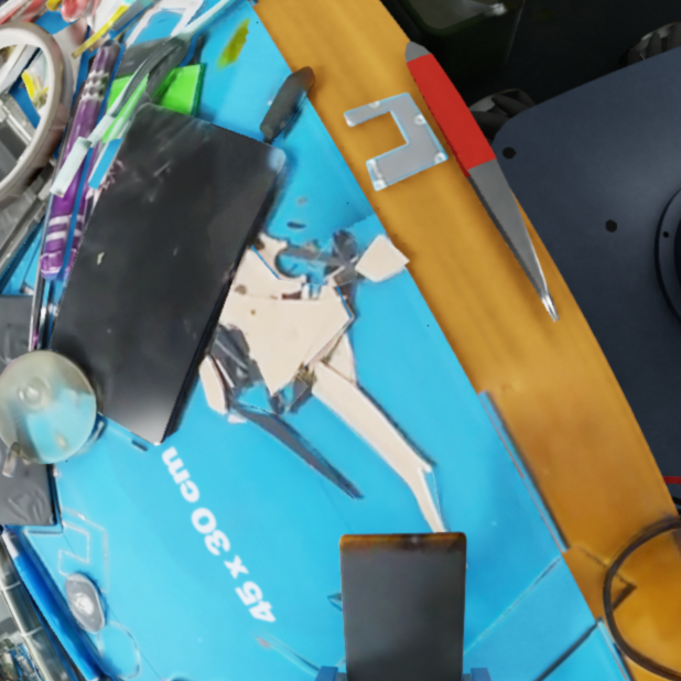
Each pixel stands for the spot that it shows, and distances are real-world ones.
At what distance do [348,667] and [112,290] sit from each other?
0.485ft

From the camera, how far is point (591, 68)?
0.700 m

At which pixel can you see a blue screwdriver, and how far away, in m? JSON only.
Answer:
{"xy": [33, 577], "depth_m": 0.190}

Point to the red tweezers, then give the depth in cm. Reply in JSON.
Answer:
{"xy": [487, 174], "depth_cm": 15.9}

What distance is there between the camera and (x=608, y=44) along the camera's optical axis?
69.4cm

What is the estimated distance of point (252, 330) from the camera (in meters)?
0.174

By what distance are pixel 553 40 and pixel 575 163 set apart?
0.405 metres

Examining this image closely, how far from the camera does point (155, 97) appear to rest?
0.600 ft

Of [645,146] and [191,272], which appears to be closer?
[191,272]

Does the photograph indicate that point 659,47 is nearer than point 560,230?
No

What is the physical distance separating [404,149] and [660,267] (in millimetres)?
397

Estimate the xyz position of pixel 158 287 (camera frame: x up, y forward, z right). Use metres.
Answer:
(0.020, 0.180, -0.065)

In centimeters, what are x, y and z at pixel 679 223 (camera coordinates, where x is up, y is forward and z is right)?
(12.6, 43.9, 32.8)

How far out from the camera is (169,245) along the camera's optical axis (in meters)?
0.179

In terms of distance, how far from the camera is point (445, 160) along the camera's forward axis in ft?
0.553

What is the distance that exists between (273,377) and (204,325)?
0.030 m

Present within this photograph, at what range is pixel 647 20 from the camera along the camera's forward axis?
0.680 metres

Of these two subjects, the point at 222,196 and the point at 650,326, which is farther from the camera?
the point at 650,326

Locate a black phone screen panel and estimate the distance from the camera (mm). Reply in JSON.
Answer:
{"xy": [202, 172], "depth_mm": 176}

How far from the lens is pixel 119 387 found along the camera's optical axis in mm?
184
